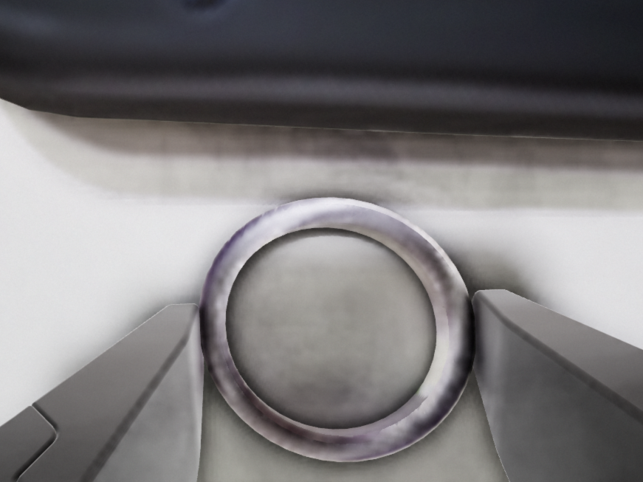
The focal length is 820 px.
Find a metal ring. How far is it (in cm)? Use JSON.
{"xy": [360, 445], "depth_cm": 10.8}
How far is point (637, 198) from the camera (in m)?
0.117
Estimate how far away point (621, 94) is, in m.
0.085
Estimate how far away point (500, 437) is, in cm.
10.0
